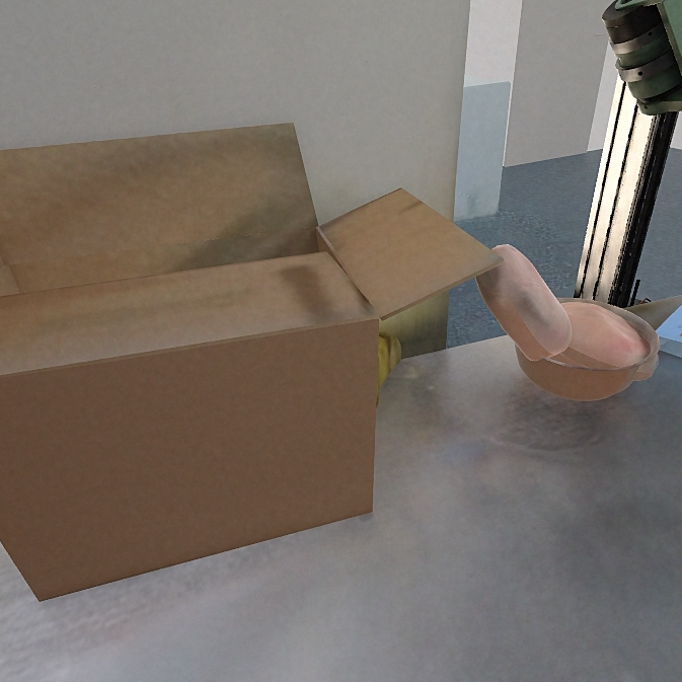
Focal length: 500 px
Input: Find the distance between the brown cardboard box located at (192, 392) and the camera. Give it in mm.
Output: 410 mm
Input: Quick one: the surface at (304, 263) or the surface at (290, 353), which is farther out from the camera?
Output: the surface at (304, 263)
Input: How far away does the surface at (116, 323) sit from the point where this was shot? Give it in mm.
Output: 409 mm
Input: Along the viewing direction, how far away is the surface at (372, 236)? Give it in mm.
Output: 548 mm
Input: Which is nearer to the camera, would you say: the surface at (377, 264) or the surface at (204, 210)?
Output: the surface at (377, 264)
